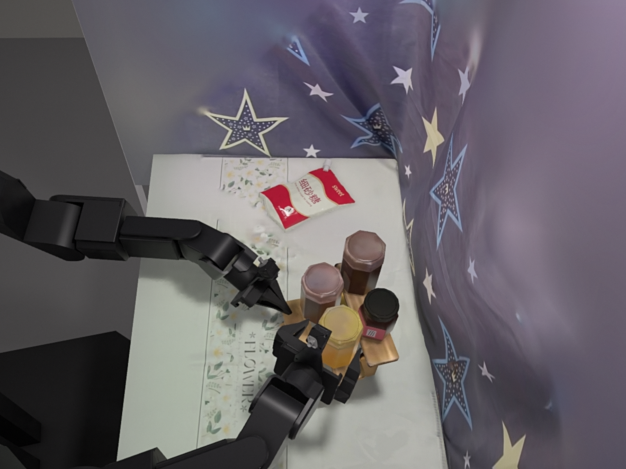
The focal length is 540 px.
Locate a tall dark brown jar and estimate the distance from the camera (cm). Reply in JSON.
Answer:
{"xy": [355, 284], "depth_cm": 93.3}

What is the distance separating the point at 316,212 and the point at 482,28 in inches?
22.47

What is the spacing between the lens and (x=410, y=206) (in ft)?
3.791

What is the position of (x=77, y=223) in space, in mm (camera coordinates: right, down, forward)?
(-446, -21, 1021)

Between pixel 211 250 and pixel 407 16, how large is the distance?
561mm

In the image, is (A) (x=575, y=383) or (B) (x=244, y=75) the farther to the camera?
(B) (x=244, y=75)

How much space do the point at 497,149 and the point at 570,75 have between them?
0.171 meters

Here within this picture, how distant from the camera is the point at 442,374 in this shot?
101.1 cm

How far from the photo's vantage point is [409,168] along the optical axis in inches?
47.17

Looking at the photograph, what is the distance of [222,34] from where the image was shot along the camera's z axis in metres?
1.057

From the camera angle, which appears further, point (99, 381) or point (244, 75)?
point (99, 381)

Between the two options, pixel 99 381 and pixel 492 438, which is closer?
pixel 492 438

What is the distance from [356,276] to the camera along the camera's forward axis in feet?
2.988

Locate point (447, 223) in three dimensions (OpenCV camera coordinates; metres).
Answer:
(0.218, -0.018, 0.882)

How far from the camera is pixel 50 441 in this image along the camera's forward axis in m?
1.419

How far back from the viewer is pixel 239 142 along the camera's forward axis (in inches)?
51.41

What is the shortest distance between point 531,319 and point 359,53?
0.659 metres

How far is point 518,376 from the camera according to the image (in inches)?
26.55
